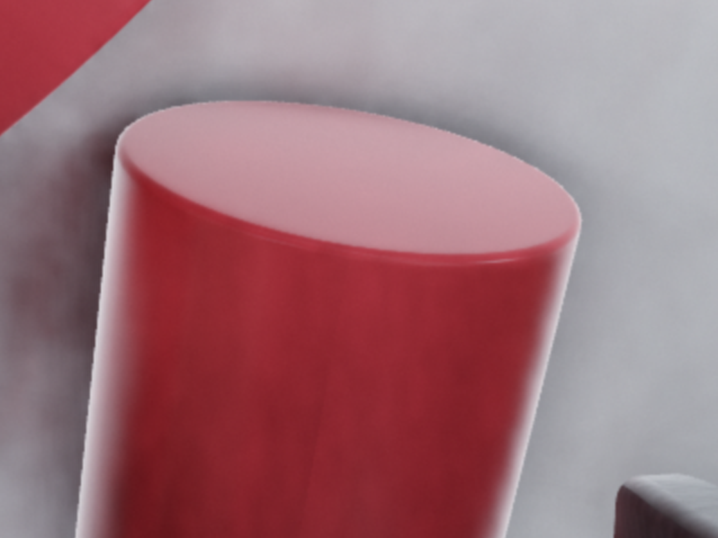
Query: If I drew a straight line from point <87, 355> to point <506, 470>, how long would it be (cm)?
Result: 4.4 cm
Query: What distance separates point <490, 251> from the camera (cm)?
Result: 9.2 cm
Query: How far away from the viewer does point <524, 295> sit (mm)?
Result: 95 mm
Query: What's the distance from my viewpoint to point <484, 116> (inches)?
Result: 4.9 in
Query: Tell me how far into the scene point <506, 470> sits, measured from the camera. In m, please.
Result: 0.103 m
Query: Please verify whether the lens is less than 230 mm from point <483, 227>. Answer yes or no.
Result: Yes
